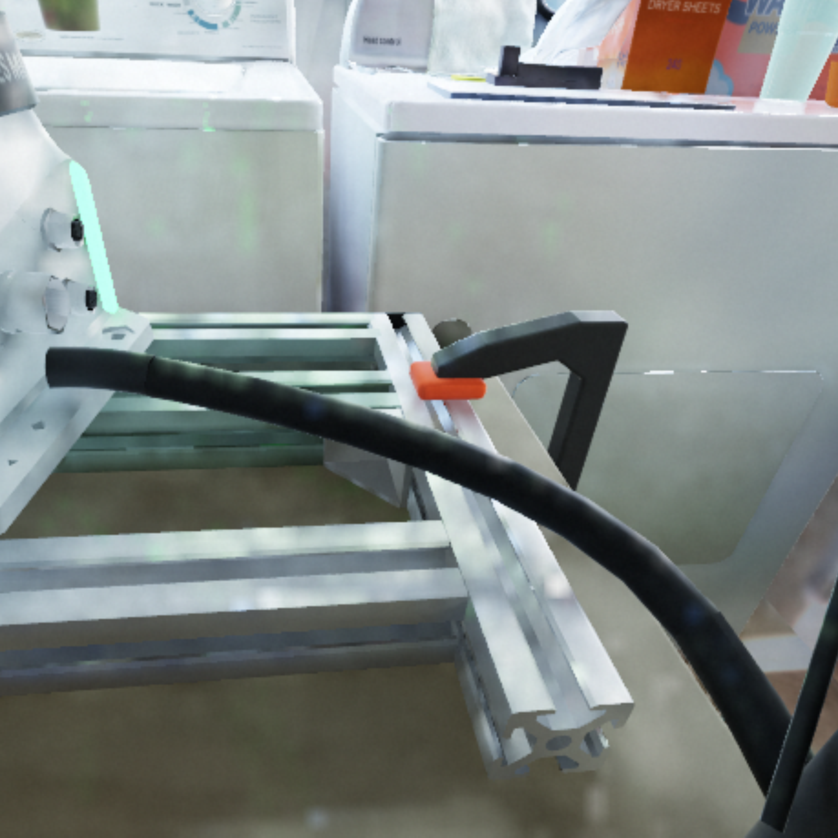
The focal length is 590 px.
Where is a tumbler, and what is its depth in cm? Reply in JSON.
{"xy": [815, 20], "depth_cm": 71.7}
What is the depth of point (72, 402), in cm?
23.6
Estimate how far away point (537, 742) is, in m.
0.177
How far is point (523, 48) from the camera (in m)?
0.982
